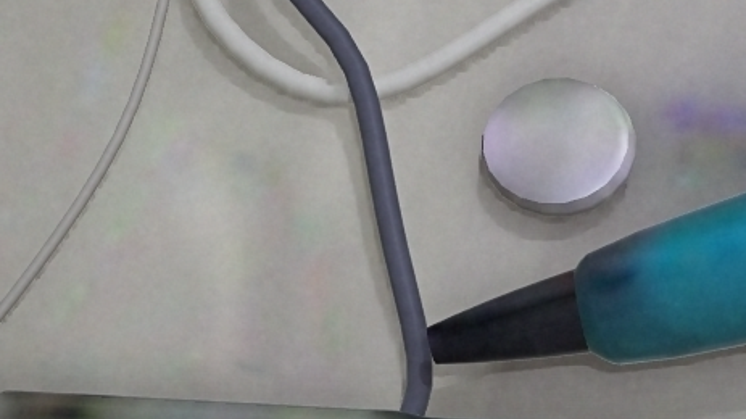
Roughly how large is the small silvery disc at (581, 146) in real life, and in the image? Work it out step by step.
Actual size ~ 2.0 cm
Opposite edges: (482, 146), (636, 146)
Apparent size = 636 - 482 = 154 px
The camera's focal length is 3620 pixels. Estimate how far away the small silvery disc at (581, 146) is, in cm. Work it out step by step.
Depth = focal length * actual size / apparent size = 3620 * 2.0 / 154 = 47.0 cm
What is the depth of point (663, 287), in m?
0.430
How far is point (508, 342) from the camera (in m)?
0.436
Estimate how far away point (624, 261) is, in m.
0.432
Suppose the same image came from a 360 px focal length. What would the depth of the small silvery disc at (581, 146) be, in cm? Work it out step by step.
Depth = focal length * actual size / apparent size = 360 * 2.0 / 154 = 4.7 cm
